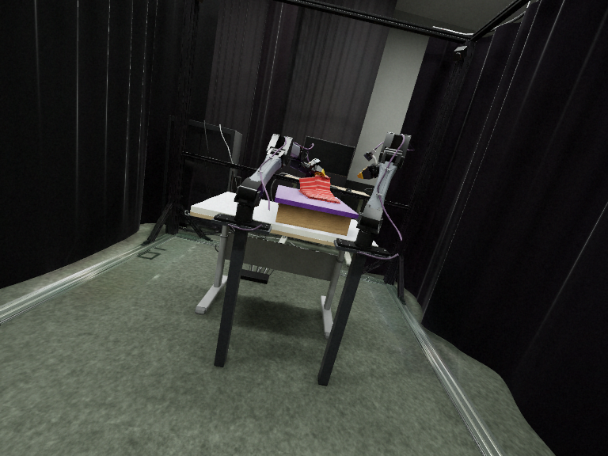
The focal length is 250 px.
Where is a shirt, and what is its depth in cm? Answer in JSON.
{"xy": [312, 192], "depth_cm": 126.7}
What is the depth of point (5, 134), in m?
1.104
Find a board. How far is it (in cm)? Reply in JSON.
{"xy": [317, 218], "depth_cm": 106.9}
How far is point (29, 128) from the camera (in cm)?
115.7
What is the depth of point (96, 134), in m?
1.512
